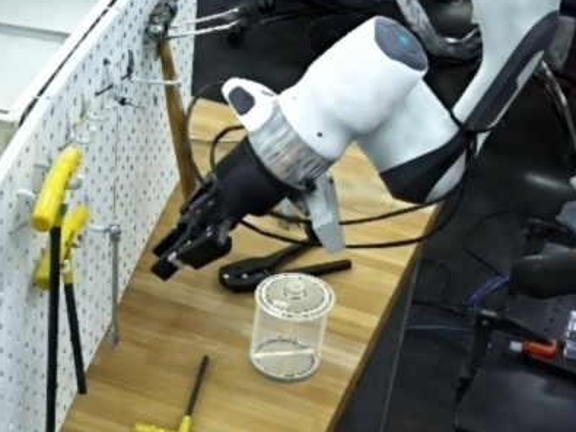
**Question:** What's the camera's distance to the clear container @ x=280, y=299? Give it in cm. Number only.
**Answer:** 134

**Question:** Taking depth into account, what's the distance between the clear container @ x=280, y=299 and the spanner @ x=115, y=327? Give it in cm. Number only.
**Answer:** 19

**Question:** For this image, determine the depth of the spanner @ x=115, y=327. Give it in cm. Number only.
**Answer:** 129

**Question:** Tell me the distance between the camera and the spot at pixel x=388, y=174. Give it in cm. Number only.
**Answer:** 120

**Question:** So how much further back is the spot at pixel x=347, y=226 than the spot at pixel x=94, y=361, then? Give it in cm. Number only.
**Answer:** 33

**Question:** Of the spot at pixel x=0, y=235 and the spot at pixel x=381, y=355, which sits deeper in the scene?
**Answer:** spot at pixel x=381, y=355

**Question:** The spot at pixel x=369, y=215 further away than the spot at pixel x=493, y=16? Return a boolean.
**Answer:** true

